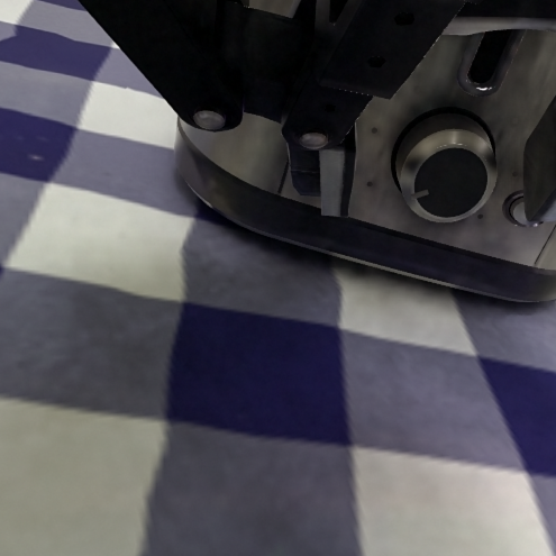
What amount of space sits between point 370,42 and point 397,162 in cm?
8.6

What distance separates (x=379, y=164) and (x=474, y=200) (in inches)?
1.11

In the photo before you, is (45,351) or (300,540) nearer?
(300,540)

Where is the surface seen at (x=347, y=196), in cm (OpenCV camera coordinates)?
(1.6, -1.9, 14.4)

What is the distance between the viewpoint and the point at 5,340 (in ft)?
0.461

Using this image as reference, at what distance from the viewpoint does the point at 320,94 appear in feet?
0.350

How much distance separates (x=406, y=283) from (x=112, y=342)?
0.096 m

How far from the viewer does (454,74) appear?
16.0cm

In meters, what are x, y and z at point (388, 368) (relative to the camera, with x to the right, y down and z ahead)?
(0.030, 0.024, 0.165)

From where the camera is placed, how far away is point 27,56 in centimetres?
25.9

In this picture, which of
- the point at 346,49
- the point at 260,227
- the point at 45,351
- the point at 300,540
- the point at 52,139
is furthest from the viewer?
the point at 52,139

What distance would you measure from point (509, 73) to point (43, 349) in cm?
13.0

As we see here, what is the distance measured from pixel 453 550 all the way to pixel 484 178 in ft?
0.297

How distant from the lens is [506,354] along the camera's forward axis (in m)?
0.184

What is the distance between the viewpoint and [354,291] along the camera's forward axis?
0.622ft

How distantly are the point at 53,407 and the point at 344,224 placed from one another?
0.093 m

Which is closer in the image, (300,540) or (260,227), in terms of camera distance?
(300,540)

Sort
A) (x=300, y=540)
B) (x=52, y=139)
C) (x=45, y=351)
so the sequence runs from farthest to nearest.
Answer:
(x=52, y=139) → (x=45, y=351) → (x=300, y=540)

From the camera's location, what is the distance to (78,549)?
107 millimetres

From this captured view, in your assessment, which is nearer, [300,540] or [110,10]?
[110,10]

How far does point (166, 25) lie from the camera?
0.092m

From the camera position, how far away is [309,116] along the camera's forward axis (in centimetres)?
11.3

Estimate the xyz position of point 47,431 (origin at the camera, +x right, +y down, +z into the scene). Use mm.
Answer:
(-45, 30, 125)
